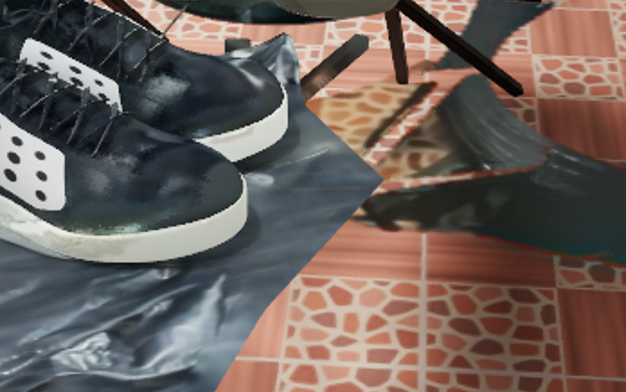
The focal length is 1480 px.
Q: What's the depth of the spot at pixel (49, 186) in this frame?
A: 1049 mm.
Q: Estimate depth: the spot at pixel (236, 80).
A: 1157 mm.
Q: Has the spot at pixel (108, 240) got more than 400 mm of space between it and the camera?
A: Yes.
